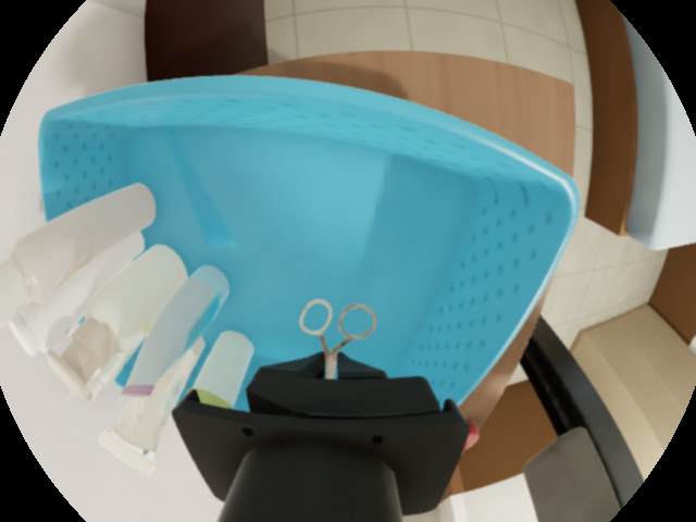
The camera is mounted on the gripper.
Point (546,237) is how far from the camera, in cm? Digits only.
9

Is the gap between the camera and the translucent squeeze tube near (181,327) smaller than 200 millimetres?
yes

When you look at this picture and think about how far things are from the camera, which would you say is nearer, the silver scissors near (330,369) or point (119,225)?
point (119,225)

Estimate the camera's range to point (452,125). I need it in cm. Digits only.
7

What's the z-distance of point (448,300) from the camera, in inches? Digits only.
7

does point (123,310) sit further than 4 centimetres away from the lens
yes

